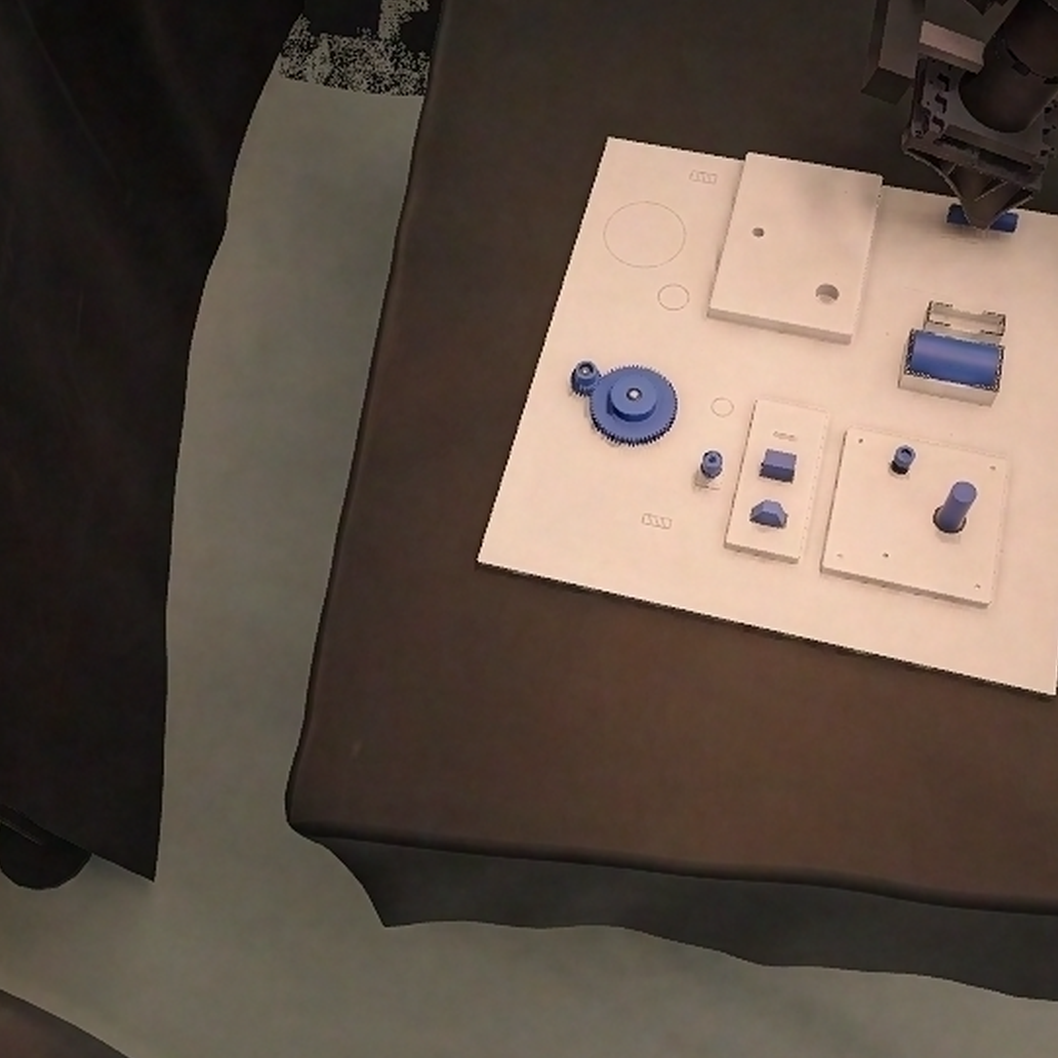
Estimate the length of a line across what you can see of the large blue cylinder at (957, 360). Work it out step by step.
True span ≈ 6.0 cm
Endpoints: (909, 352), (997, 368)
Apparent span = √((997 − 909)² + (368 − 352)²) = 89 px
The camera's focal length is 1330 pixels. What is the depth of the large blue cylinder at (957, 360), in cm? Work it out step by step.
Depth = focal length × true span ÷ apparent span = 1330 × 6.0 ÷ 89 = 89.7 cm
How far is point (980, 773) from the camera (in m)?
0.830
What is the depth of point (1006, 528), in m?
0.898
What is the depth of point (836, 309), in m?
0.969
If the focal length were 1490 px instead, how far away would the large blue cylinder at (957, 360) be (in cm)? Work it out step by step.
Depth = focal length × true span ÷ apparent span = 1490 × 6.0 ÷ 89 = 100.4 cm
